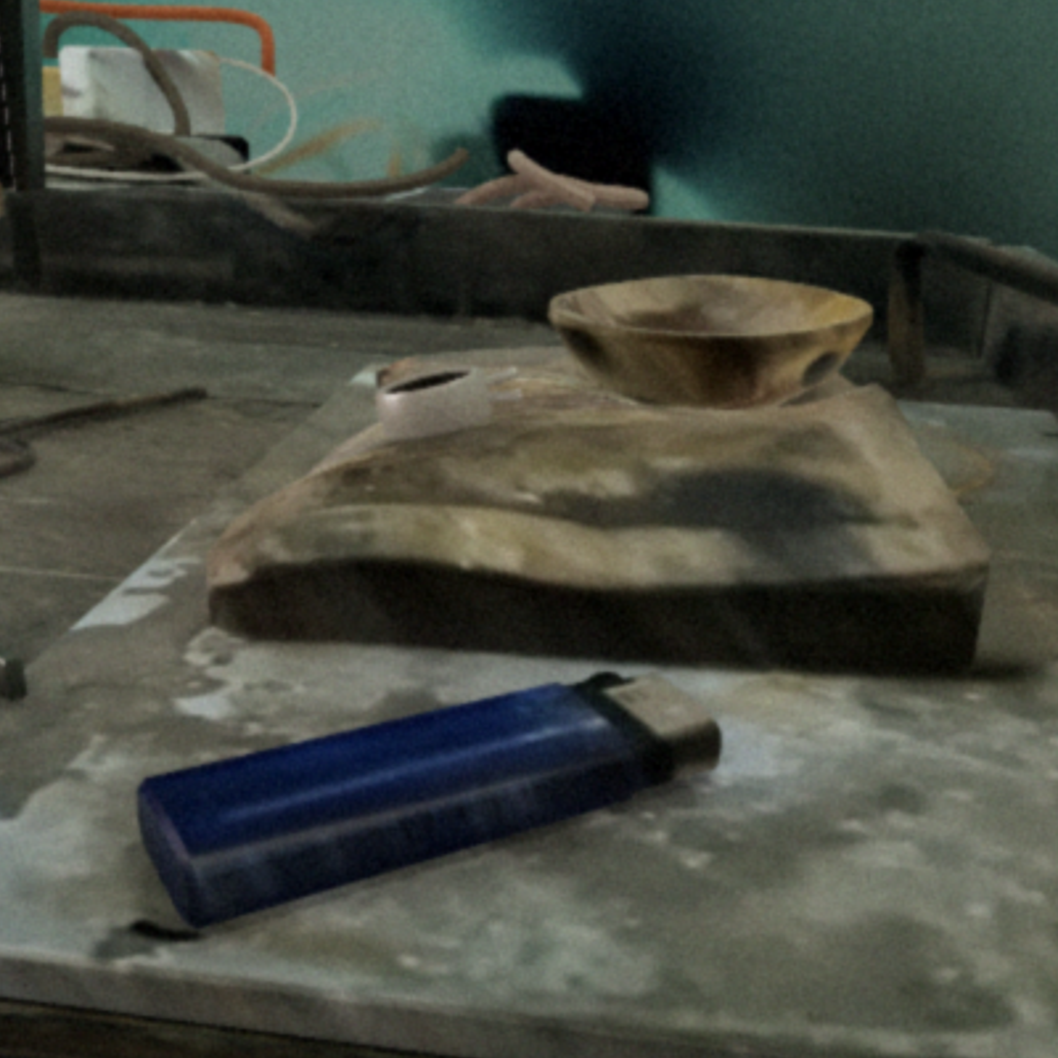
Question: How far from the shallow round bowl located at column 720, row 368 is the brown block located at column 638, row 543?
Answer: about 7.4 cm

Question: Give an estimate of the overall length of the blue lighter.
Answer: about 8.1 cm

Question: Farther one, the blue lighter or the shallow round bowl?
Answer: the shallow round bowl

